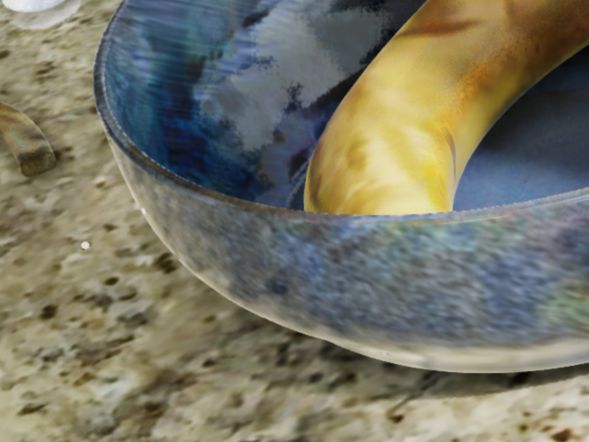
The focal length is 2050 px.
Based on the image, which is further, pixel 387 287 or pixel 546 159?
pixel 546 159

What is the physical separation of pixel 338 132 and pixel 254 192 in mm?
46

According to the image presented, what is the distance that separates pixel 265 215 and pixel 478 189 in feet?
0.367

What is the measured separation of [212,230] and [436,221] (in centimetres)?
5.3

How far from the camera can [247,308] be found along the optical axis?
0.432 metres

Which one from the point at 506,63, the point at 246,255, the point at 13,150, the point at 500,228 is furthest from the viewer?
the point at 13,150

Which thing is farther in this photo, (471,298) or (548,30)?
(548,30)

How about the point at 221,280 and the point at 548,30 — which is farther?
the point at 548,30

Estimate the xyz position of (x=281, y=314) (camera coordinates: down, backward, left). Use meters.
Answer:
(0.019, -0.420, 0.003)

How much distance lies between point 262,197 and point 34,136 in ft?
0.315

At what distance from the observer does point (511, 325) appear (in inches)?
15.66

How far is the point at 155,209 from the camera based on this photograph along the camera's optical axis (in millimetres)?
432

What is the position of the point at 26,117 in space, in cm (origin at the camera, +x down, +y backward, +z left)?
(-3.0, -58.2, 7.6)

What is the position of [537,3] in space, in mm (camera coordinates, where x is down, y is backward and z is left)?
(-53, -500, -59)

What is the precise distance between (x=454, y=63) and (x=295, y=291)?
10.1 cm

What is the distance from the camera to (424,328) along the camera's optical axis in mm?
402

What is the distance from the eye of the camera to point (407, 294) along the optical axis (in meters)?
0.396

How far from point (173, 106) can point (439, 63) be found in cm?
6.6

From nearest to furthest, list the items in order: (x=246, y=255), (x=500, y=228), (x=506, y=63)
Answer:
1. (x=500, y=228)
2. (x=246, y=255)
3. (x=506, y=63)

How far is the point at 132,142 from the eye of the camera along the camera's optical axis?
0.433 meters

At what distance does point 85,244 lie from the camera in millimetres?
525

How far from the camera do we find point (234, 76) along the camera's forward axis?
521 millimetres

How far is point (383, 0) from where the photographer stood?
0.542m
